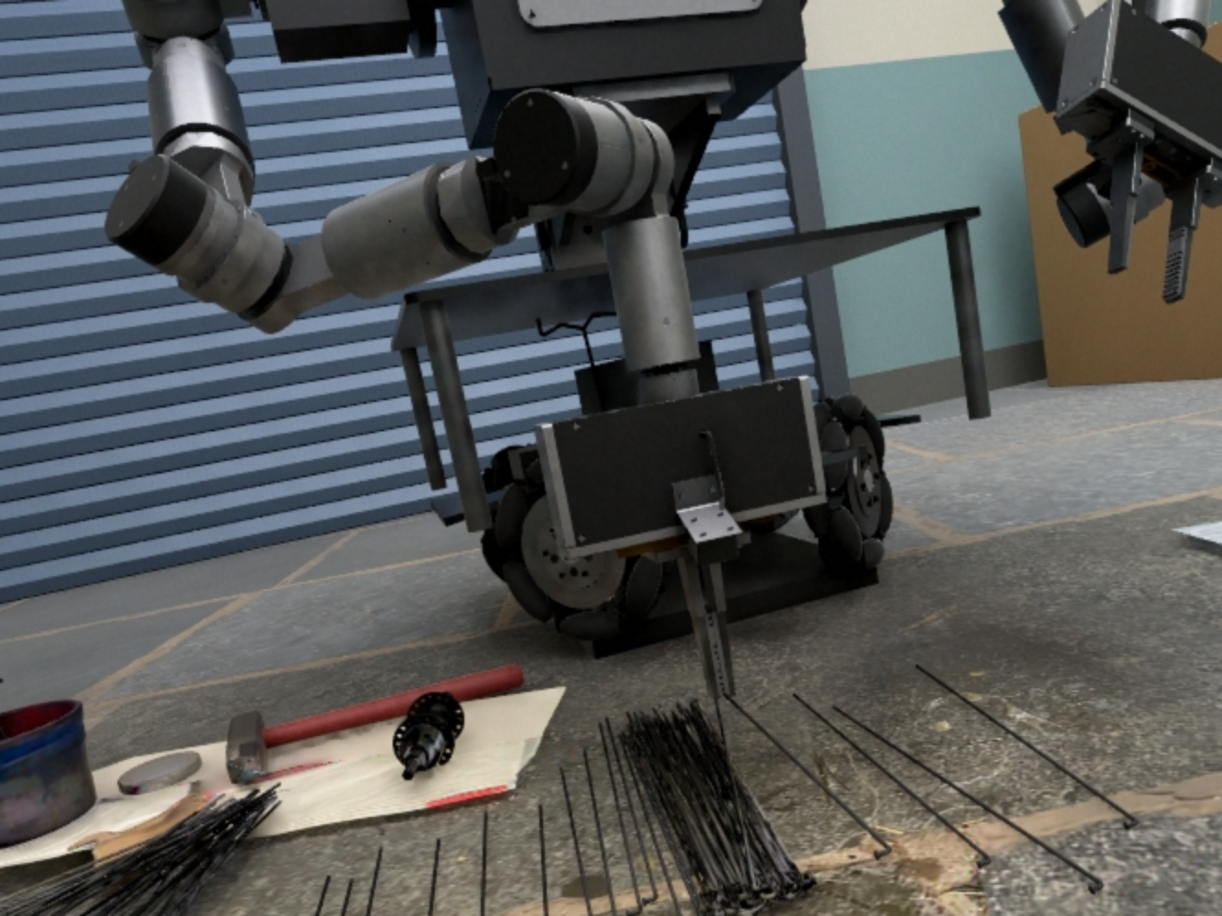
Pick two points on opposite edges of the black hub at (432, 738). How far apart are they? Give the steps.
Real size ~ 4.0 cm
Opposite edges: (403, 721), (453, 751)
Size in the image = sqrt((453 - 403)**2 + (751 - 721)**2) = 58 px
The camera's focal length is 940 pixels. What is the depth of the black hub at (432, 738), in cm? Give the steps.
Depth = focal length * real size / size in the image = 940 * 4.0 / 58 = 64.8 cm
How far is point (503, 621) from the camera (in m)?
1.07
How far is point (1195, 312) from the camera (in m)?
2.10
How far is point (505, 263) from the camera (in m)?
2.31
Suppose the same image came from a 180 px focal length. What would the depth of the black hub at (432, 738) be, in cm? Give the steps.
Depth = focal length * real size / size in the image = 180 * 4.0 / 58 = 12.4 cm
